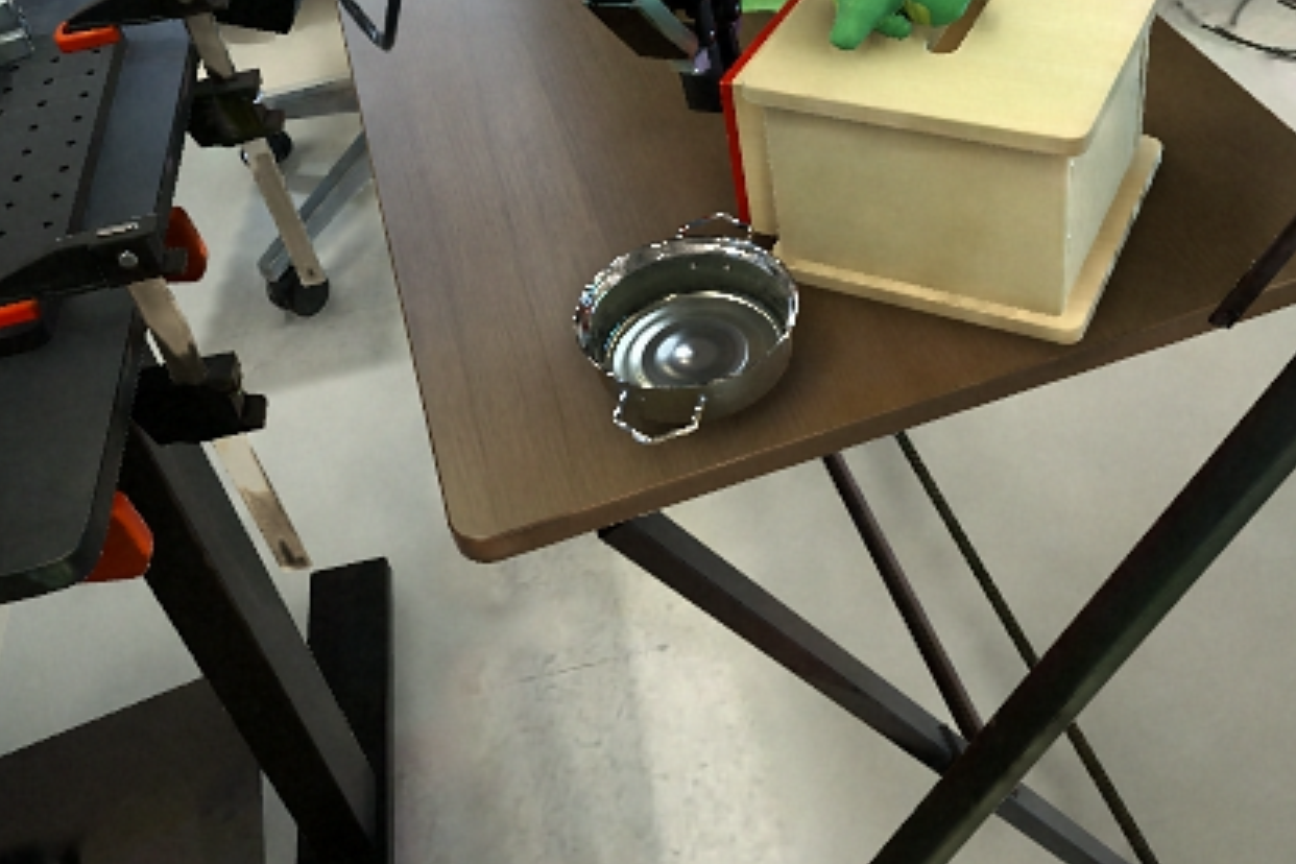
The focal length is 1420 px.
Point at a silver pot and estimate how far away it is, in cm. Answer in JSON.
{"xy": [649, 320], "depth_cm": 66.9}
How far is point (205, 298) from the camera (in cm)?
190.1
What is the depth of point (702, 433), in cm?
61.0
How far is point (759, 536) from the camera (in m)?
1.457
